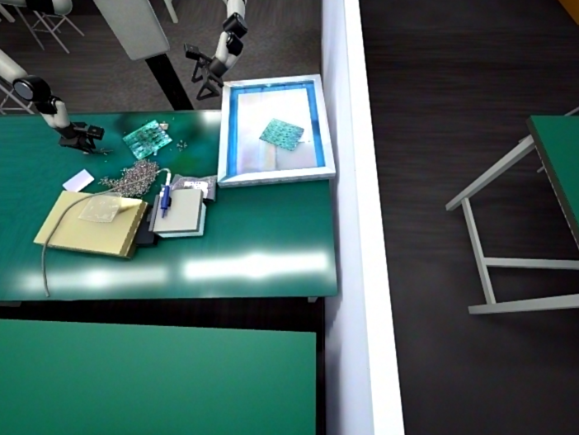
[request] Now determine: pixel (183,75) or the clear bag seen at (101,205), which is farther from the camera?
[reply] pixel (183,75)
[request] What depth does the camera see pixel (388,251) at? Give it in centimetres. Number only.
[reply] 157.5
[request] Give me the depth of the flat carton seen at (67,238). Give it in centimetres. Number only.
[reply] 81.8
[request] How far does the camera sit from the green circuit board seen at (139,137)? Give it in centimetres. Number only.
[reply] 104.0
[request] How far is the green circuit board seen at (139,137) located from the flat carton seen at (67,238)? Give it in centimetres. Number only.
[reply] 46.0
